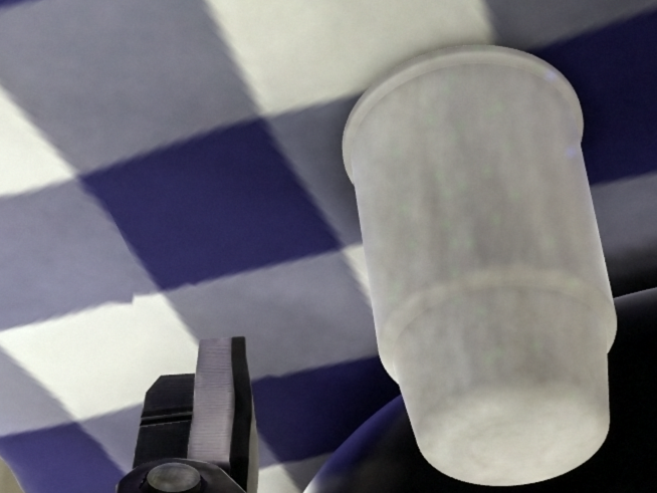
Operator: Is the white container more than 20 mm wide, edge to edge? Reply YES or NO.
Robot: YES
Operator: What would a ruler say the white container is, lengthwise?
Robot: It measures roughly 77 mm.
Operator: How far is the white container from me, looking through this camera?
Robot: It's 182 mm away.
